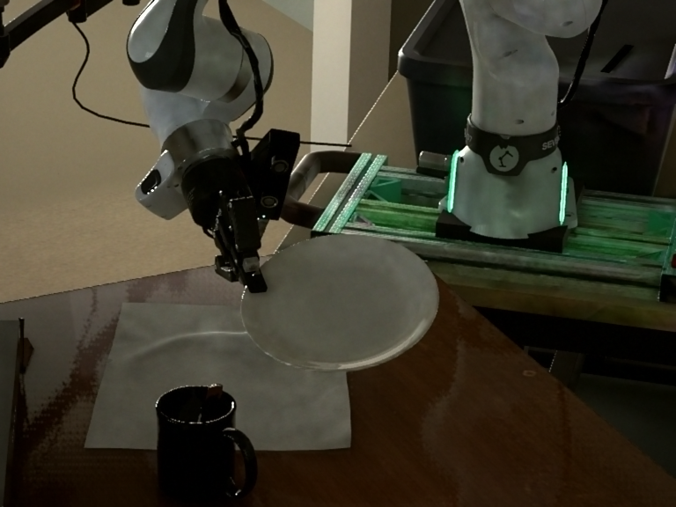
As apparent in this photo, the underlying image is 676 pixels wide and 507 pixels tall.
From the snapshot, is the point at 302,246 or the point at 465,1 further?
the point at 465,1

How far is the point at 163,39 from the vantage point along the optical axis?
224.4 cm

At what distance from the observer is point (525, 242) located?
2.618 meters

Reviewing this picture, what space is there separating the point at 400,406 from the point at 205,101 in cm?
43.0

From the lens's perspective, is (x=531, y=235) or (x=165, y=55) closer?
(x=165, y=55)

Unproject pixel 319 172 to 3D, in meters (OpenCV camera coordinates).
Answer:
(-0.026, -0.118, 2.894)

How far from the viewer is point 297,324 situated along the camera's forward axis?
2202 mm

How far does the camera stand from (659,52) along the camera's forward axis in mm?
2858

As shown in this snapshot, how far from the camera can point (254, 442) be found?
2.147 metres

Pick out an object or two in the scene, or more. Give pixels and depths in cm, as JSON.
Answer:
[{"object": "white plate", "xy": [311, 295], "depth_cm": 223.5}, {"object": "black mug", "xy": [194, 463], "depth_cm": 201.1}]

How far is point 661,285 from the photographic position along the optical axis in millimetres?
2567

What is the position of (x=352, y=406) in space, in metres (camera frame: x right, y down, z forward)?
(0.016, 0.171, 2.229)

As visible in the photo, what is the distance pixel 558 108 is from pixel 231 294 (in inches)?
20.94

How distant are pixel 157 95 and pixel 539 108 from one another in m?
0.510

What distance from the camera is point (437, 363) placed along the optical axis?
232.6 cm

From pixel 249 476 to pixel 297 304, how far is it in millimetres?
284

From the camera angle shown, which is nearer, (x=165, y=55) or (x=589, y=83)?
(x=165, y=55)

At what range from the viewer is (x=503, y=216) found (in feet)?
8.548
